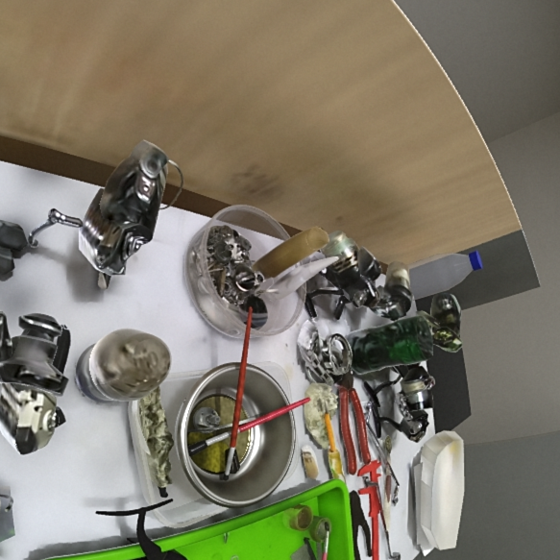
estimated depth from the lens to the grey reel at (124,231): 23 centimetres
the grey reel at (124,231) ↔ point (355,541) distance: 51 centimetres
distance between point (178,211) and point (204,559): 37 centimetres
